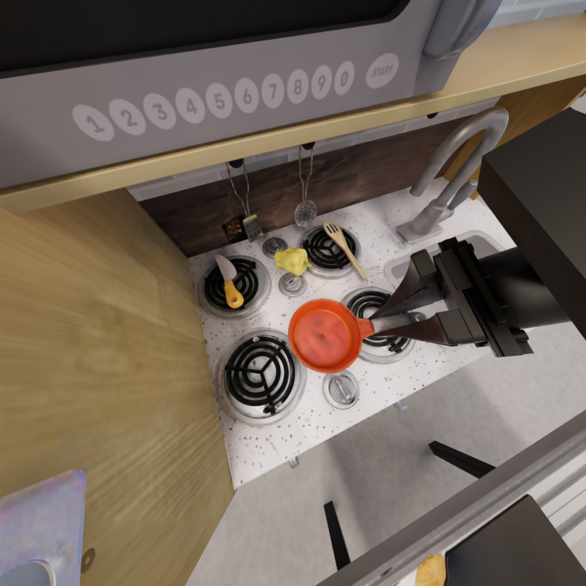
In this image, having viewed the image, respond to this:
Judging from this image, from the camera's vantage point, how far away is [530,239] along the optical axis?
75mm

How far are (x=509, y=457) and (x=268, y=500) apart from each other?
36.63 inches

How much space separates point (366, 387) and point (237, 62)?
343 millimetres

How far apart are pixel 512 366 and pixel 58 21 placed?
1410 millimetres

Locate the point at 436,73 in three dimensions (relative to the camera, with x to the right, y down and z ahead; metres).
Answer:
(0.107, -0.162, 0.133)

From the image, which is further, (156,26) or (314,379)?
(314,379)

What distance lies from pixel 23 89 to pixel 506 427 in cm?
133.9

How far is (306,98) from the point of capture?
0.12 m

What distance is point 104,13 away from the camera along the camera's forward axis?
7.4 cm

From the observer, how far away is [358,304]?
30.5 cm

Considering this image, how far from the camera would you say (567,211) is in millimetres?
64

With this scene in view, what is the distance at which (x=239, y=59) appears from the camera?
0.302ft

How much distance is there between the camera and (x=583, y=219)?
61mm

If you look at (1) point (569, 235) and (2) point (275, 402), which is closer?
(1) point (569, 235)

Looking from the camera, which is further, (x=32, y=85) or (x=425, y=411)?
(x=425, y=411)

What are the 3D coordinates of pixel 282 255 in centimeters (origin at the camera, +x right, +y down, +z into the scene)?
(-1.9, -6.8, 32.7)

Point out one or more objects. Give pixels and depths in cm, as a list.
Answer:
- yellow bell pepper (295, 260): 30.6 cm
- turner (251, 217): 29.2 cm
- wooden utensil (340, 243): 35.9 cm
- orange pot (339, 339): 23.9 cm
- tap spout (483, 118): 20.2 cm
- stove knob (342, 392): 24.7 cm

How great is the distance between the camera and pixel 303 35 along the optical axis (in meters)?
0.09
